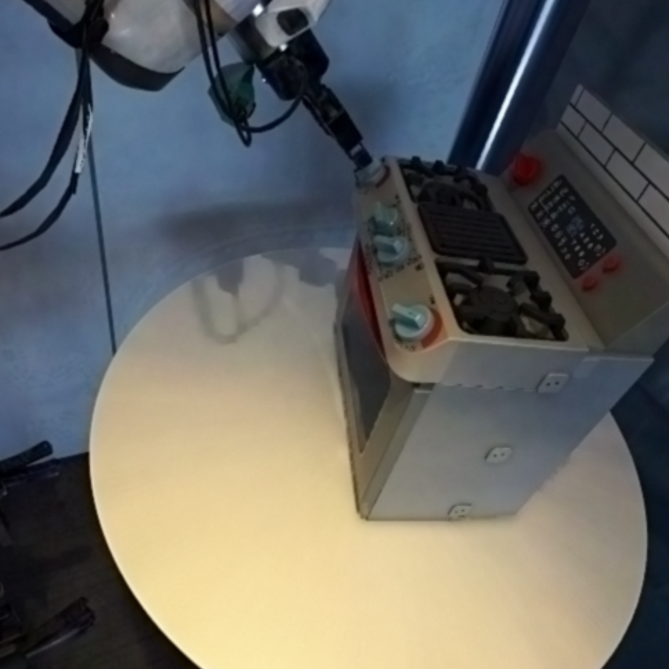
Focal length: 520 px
Input: For the spot at pixel (x=561, y=474) and the grey toy stove at (x=567, y=302), which is farther from the camera?
A: the spot at pixel (x=561, y=474) B: the grey toy stove at (x=567, y=302)
Output: A
Input: What's the distance from my viewpoint to the spot at pixel (x=487, y=524)?
A: 0.415 m B: 0.764 m C: 0.225 m D: 1.407 m
Output: B
Input: In this image, is the spot at pixel (x=314, y=94) over 1.1 m away from the camera?
A: Yes B: No
Output: B
Input: I want to know how far the spot at pixel (x=212, y=347) is from the camera.
A: 0.641 m B: 0.908 m
Output: B
